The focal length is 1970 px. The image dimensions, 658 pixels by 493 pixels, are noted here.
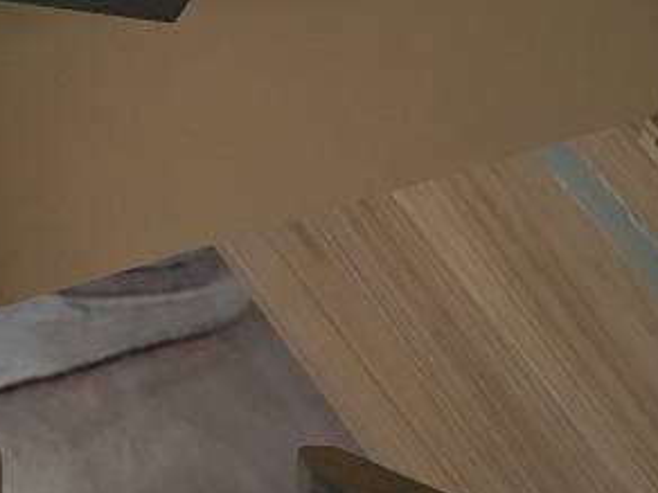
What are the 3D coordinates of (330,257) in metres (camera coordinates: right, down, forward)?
(0.000, 0.004, 0.685)

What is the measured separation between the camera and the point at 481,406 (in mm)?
633

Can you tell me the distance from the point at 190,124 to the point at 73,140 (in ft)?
0.059

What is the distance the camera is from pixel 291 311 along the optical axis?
2.448 ft

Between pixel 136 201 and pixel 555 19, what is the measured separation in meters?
0.067

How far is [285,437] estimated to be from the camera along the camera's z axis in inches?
30.92

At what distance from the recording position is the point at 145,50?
25.9cm

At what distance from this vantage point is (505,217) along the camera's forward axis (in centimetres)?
55.3

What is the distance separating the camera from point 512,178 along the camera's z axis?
539 mm

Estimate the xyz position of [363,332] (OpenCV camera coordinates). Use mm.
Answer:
(12, 30, 691)

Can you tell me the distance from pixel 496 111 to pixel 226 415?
488 mm

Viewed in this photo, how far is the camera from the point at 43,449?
0.766 meters

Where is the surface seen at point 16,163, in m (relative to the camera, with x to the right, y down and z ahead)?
(-0.043, -0.012, 0.270)

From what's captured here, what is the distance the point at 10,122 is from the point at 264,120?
1.63 inches

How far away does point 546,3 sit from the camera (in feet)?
0.942

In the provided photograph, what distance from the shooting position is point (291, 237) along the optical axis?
0.708m
